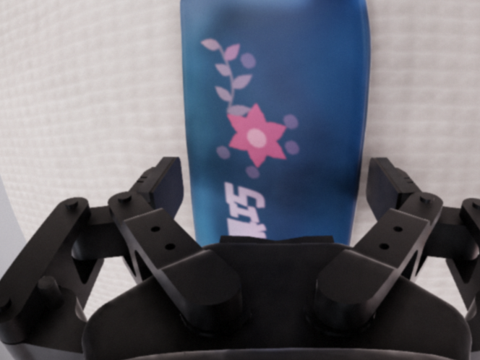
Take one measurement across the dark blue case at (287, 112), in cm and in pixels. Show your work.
Actual size: about 8.0 cm
Edges: (184, 113), (367, 112)
Size in pixels = sqrt((367 - 184)^2 + (113 - 112)^2) = 183 px
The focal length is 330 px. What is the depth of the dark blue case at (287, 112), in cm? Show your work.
Depth = focal length * actual size / size in pixels = 330 * 8.0 / 183 = 14.4 cm
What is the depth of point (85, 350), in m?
0.049
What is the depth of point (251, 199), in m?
0.154
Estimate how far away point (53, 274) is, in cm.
6.8
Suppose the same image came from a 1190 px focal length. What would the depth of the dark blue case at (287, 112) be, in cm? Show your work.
Depth = focal length * actual size / size in pixels = 1190 * 8.0 / 183 = 52.0 cm
